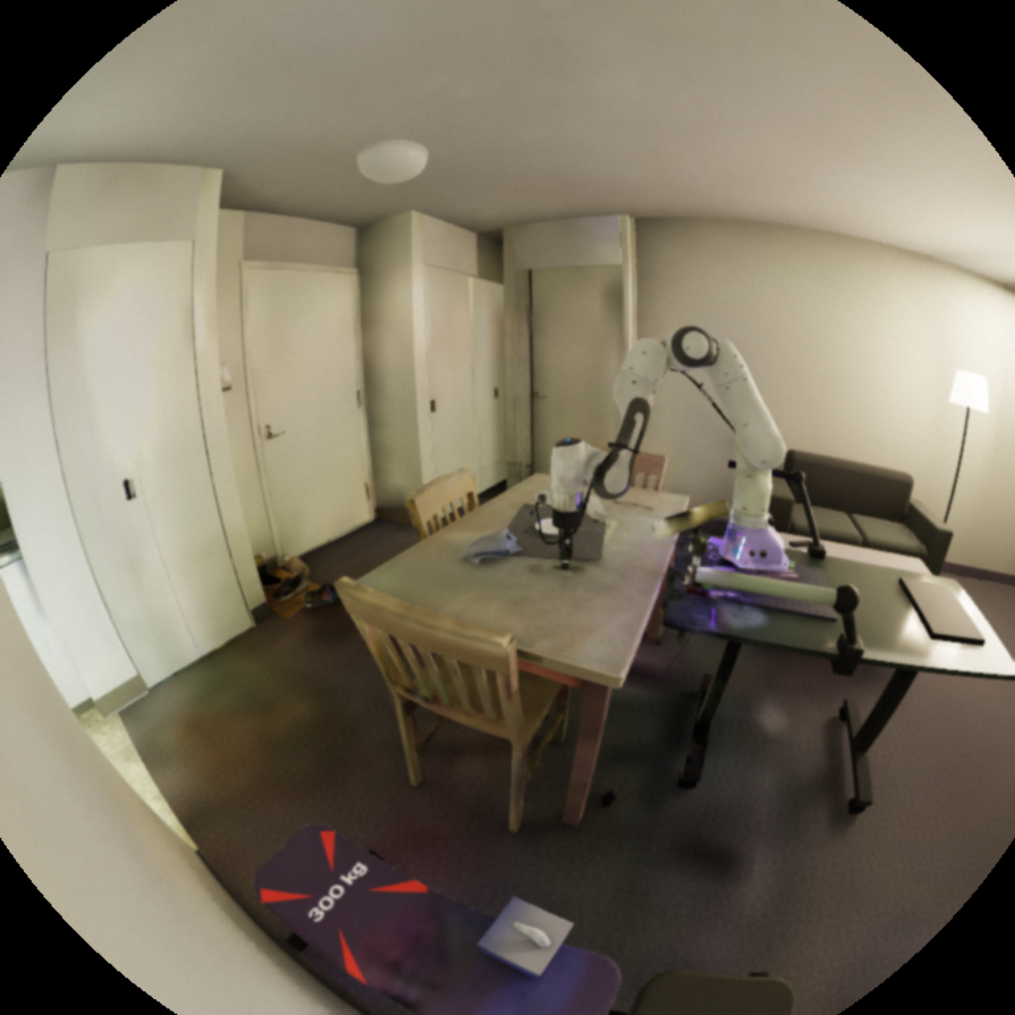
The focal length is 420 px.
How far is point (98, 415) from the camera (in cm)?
111.7
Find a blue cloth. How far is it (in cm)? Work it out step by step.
Position in the image: (502, 538)
Opposite edges: (466, 557), (516, 538)
Apparent size = √((516 - 466)² + (557 - 538)²) = 53 px
Physical size ≈ 17.2 cm
Distance from the camera = focal length · physical size / apparent size = 420 · 17.2 / 53 = 136.3 cm
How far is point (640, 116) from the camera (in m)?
1.180
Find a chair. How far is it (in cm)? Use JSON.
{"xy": [490, 674], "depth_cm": 118.5}
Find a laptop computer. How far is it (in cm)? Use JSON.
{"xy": [936, 607], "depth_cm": 78.1}
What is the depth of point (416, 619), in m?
0.729
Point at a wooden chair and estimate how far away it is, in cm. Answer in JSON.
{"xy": [438, 490], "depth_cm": 153.4}
